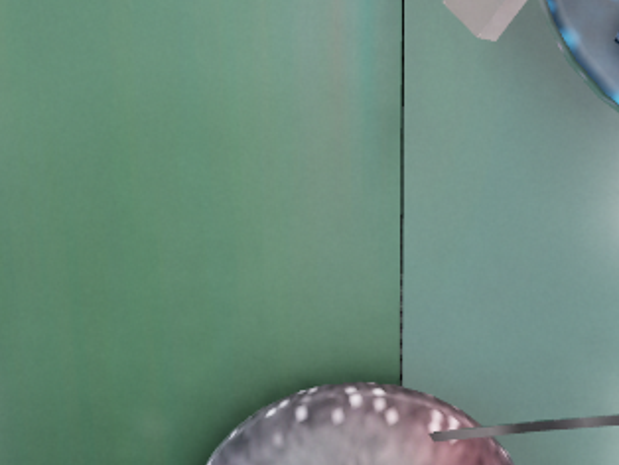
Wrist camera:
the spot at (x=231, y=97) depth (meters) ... 0.134
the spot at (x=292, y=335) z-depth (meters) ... 0.143
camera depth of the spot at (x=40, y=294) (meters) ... 0.143
